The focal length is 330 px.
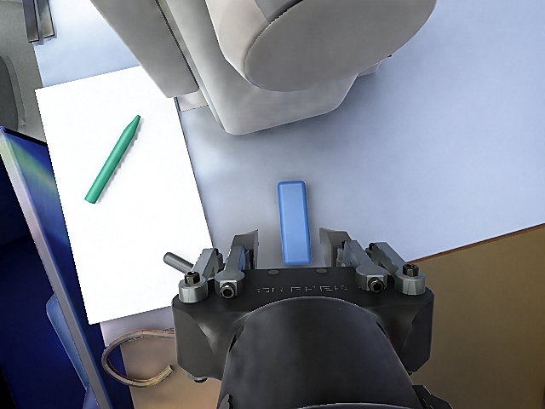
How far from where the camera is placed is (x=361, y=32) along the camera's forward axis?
0.101 meters

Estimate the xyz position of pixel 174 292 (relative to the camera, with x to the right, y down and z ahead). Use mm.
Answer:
(-79, 71, 270)

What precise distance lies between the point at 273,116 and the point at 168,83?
87mm

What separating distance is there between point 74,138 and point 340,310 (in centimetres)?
27.9

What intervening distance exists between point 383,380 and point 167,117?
265mm

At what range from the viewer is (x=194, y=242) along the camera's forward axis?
273 mm

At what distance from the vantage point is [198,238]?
27.3 cm

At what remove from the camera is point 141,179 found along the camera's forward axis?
27.7cm

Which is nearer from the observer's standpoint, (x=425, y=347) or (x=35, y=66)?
(x=425, y=347)

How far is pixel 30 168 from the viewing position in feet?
1.158

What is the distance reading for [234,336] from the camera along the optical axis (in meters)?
0.096

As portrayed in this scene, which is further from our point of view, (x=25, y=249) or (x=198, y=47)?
(x=25, y=249)

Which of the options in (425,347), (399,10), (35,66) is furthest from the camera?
(35,66)

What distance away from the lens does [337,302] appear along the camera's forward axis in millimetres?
90

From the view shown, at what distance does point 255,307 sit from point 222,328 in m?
0.013

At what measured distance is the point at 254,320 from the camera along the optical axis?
9.0 cm

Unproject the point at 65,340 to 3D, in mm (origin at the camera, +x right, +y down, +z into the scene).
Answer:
(-343, 226, 557)
